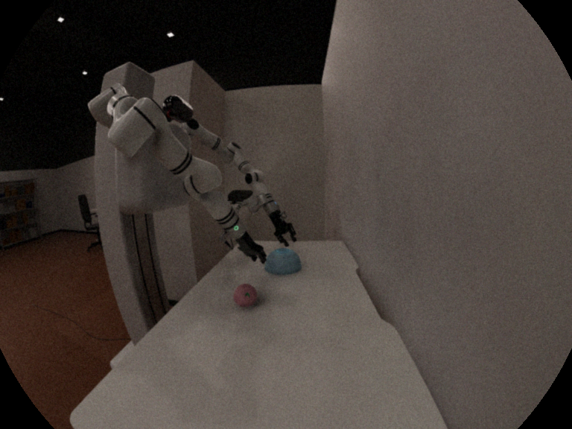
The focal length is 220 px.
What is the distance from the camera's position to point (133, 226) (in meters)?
0.66

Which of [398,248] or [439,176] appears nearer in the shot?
[439,176]

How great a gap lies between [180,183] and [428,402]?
0.88 meters

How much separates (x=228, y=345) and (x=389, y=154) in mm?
604

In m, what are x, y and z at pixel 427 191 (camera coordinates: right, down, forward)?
(0.256, -0.041, 0.334)

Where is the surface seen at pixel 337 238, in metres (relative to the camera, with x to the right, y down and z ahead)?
(0.345, 0.161, 1.417)

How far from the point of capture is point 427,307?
308 mm

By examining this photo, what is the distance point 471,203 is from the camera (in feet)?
0.71

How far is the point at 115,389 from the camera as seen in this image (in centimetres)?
21.4

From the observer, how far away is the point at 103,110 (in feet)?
1.21

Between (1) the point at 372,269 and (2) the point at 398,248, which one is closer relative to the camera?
(2) the point at 398,248

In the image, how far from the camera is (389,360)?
332 mm

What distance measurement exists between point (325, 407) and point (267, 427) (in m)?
0.10

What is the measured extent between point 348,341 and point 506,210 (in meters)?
0.40

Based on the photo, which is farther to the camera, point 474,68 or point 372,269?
point 372,269

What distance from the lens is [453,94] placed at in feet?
0.71

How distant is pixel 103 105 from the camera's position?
1.190 feet
